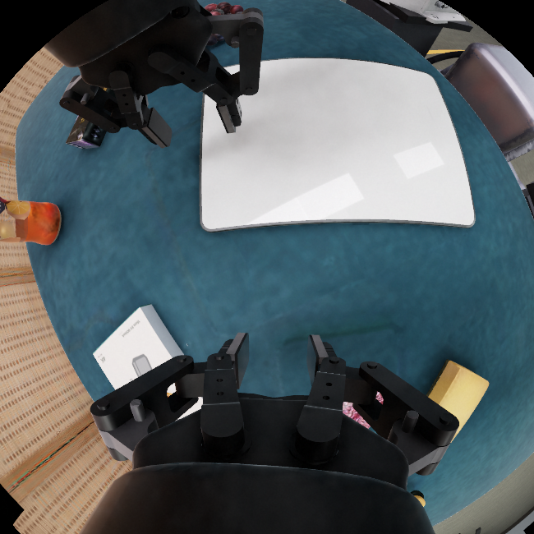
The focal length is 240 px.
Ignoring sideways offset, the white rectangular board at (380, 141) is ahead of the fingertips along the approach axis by 8 cm.
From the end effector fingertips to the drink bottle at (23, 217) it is 36 cm.
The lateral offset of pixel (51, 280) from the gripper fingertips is 36 cm left.
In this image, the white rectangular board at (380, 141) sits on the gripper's right.
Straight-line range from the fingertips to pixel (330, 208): 14 cm.
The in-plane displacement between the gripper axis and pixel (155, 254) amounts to 13 cm left and 6 cm up.
